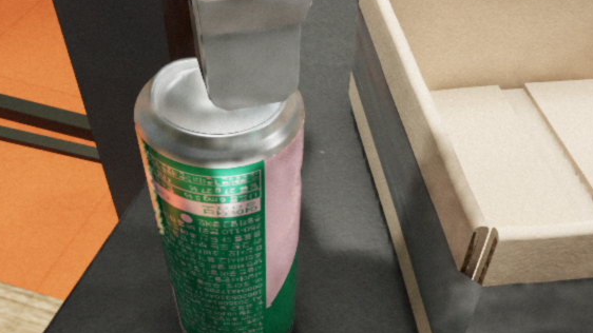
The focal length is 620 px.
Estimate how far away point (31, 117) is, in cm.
132.9
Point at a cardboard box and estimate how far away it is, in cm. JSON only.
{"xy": [505, 218], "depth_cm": 32.5}
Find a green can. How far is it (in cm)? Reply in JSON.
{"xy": [212, 194], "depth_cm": 18.3}
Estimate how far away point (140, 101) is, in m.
0.186
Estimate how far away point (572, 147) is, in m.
0.363
